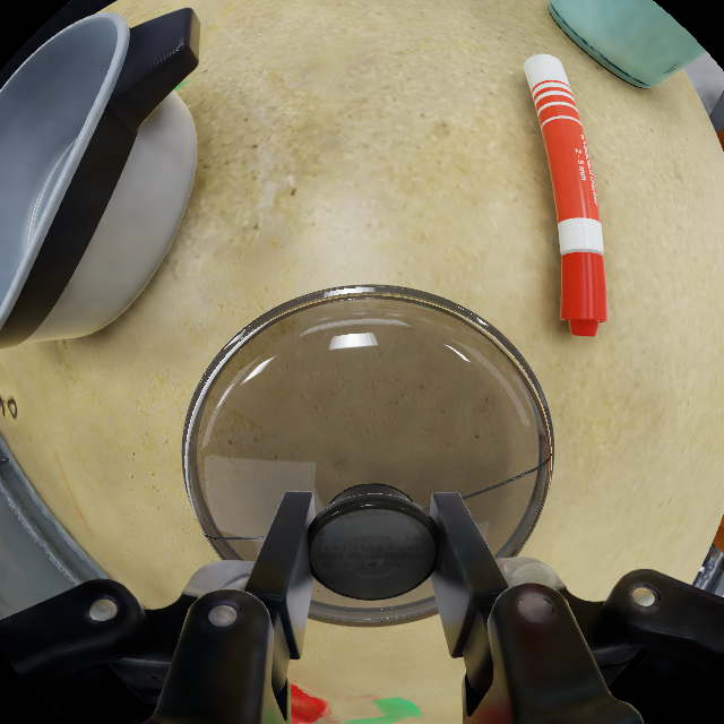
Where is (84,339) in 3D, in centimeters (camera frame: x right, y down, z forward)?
(-12.2, -1.0, 10.3)

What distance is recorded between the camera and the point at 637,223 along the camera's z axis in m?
0.097

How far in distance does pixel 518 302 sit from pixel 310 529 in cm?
9.6

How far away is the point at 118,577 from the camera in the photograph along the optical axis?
117 mm

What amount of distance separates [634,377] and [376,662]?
0.636 ft

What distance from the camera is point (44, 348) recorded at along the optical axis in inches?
4.06

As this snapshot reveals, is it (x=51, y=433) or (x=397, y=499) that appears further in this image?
(x=51, y=433)

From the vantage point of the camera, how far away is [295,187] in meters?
0.097

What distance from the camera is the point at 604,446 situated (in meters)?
0.107

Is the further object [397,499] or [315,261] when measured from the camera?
[315,261]

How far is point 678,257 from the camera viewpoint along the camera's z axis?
0.098 metres

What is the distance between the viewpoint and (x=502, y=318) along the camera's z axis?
0.335 ft

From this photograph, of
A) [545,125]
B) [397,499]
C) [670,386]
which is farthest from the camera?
[670,386]

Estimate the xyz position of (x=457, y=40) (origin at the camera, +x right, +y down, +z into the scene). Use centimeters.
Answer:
(4.4, -14.7, 8.8)

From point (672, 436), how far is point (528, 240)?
13.1 cm

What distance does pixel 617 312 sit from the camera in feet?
0.333

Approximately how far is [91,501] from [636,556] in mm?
307
